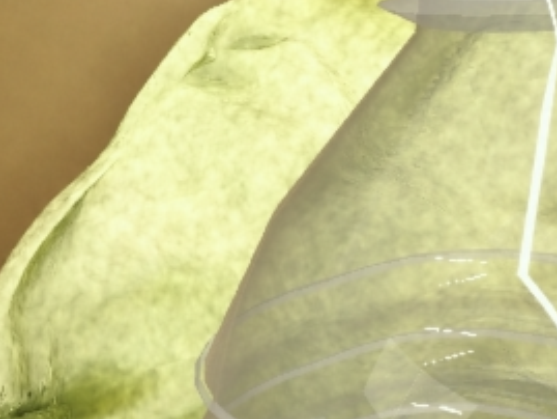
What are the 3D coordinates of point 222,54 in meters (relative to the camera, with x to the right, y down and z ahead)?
(-0.011, -0.030, 0.257)

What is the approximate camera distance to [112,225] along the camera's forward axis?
0.819ft

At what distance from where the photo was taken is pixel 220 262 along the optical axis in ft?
0.813

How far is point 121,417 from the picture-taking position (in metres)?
0.255

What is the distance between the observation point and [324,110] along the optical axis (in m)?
0.249

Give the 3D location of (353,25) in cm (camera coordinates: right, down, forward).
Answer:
(1.5, -3.6, 25.6)

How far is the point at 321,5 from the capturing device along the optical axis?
259 millimetres

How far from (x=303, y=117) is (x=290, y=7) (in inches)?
0.97

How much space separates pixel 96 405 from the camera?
25.6 centimetres

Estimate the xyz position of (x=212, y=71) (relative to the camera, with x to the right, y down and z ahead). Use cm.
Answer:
(-1.3, -2.7, 25.8)

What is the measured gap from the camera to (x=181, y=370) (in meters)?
0.252

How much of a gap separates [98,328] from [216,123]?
4.7cm

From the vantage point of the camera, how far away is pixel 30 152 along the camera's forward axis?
0.290 m

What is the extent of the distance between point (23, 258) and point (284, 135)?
0.055 m

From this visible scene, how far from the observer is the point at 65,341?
0.830 ft
